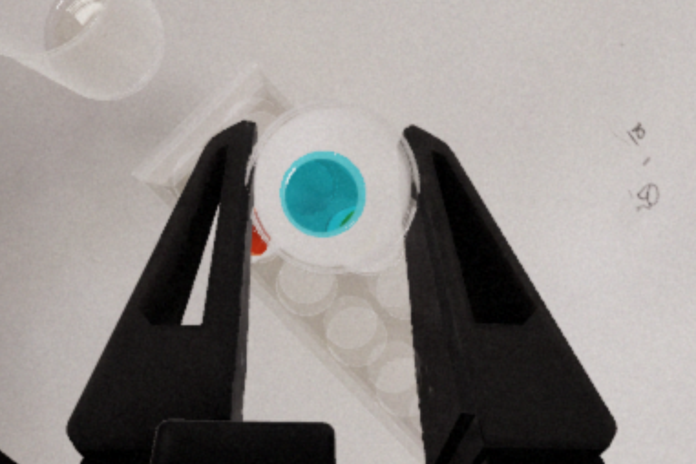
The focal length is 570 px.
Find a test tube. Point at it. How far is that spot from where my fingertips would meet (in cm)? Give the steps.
Where the fingertips would meet: at (328, 147), depth ≈ 11.8 cm
Test tube: at (344, 218), depth ≈ 17.2 cm
Ahead = object depth − fingertip depth = 17.2 − 11.8 = 5.4 cm
Right of the fingertips ≈ 0.6 cm
Down from the fingertips ≈ 1.0 cm
Distance = √(ahead² + right² + down²) = √(5.4² + 0.6² + 1.0²) = 5.5 cm
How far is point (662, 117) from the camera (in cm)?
35.3
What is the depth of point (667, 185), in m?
0.36
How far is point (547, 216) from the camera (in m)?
0.36
